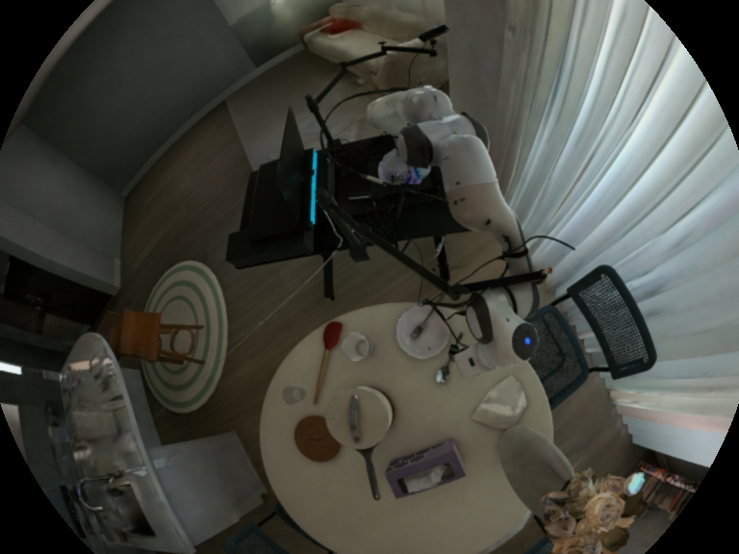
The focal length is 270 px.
Question: please estimate depth for the chair at column 619, row 370
Answer: 0.724 m.

Question: please estimate depth for the flowers at column 563, row 505
Answer: 0.224 m.

Question: please estimate depth for the purple tissue box at column 440, row 465
Answer: 0.643 m.

